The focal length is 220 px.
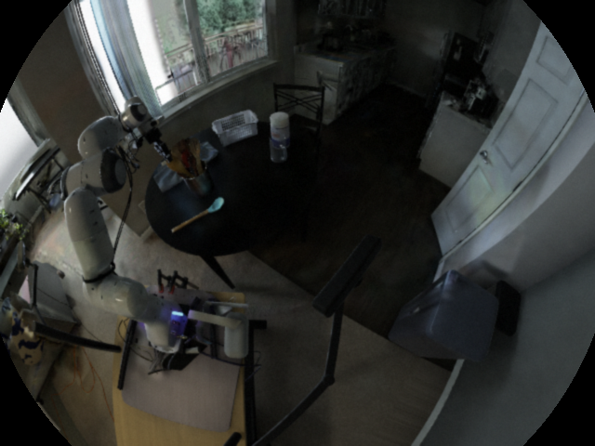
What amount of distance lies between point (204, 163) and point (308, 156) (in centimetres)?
59.0

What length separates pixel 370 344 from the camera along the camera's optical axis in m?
1.35

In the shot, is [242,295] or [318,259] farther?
[318,259]

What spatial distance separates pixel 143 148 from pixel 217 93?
81.2 centimetres

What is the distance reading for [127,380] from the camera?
1.890ft

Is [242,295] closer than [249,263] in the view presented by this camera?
Yes

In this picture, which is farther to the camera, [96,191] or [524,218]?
[524,218]

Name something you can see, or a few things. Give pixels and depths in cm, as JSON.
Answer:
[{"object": "grey bin", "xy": [430, 333], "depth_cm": 79.6}, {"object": "silver holder", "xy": [204, 182], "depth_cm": 100.7}, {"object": "white plastic basket", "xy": [224, 137], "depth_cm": 124.9}]

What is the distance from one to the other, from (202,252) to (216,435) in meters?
0.81

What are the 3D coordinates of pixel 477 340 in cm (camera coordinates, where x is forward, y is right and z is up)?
(71.9, 90.4, -59.1)

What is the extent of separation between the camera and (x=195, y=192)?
1.03 metres

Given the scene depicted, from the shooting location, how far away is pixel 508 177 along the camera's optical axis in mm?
905

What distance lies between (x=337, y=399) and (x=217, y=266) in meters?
1.21

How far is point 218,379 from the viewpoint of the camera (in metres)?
0.64

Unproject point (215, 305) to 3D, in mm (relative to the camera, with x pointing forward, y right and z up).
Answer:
(772, -321, -321)

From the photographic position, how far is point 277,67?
2033 mm

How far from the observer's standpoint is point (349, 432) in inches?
39.03

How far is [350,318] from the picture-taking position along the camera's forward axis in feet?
4.80
